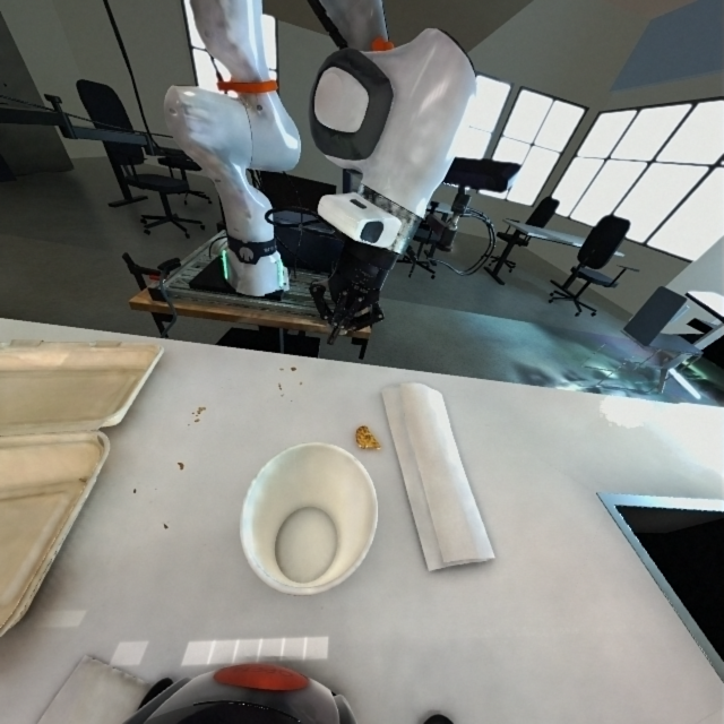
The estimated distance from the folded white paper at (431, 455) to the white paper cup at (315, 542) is 166 millimetres.
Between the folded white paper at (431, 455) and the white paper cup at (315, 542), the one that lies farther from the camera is the folded white paper.
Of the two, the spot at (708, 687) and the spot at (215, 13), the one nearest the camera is the spot at (708, 687).
